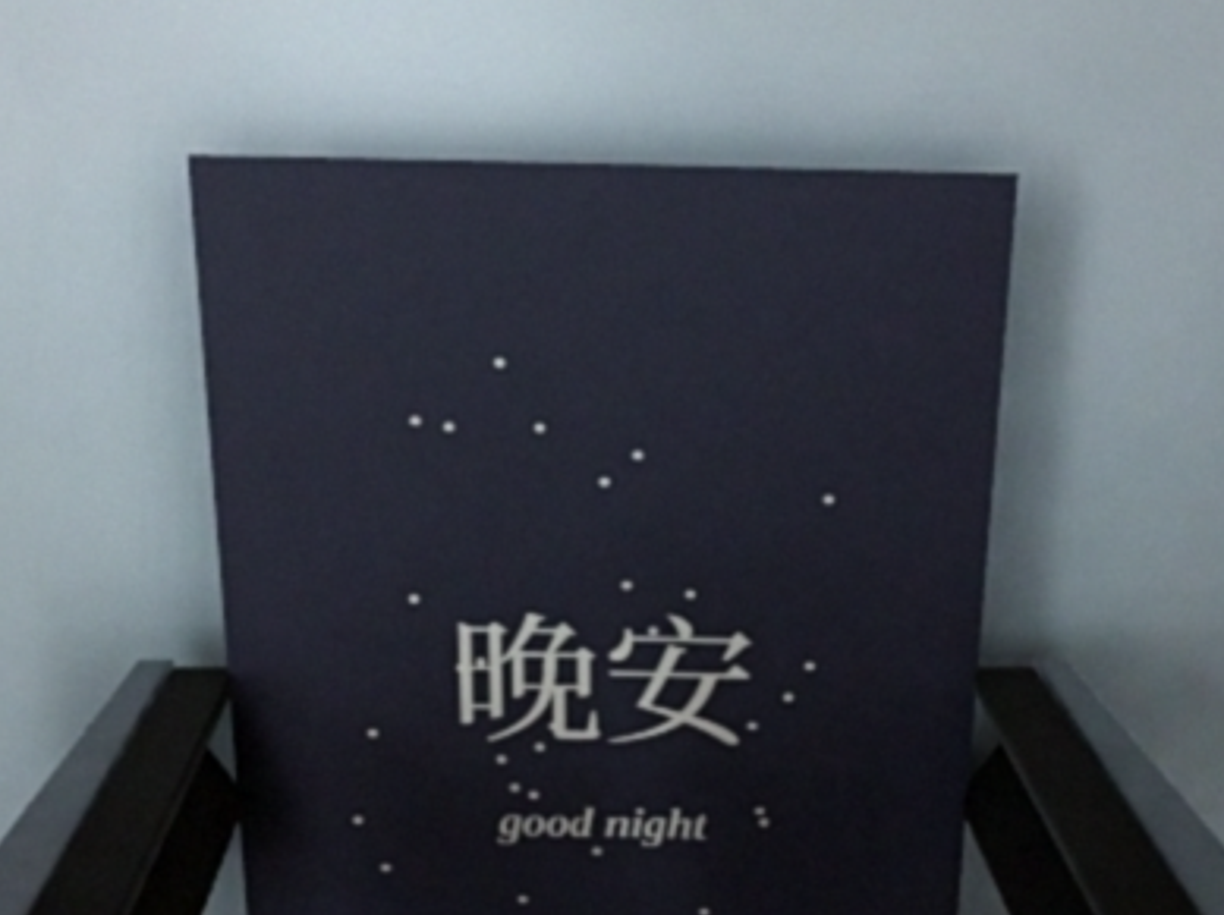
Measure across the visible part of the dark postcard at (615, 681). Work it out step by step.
Physical size ≈ 9.2 cm
Edges: (229, 674), (971, 689)
Apparent size = √((971 − 229)² + (689 − 674)²) = 742 px
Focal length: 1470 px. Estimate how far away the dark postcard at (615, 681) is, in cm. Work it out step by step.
Depth = focal length × physical size / apparent size = 1470 × 9.2 / 742 = 18.2 cm
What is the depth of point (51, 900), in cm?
13.7
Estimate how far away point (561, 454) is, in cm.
17.3
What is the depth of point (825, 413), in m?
0.172
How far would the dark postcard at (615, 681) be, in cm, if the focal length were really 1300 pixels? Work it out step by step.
Depth = focal length × physical size / apparent size = 1300 × 9.2 / 742 = 16.1 cm
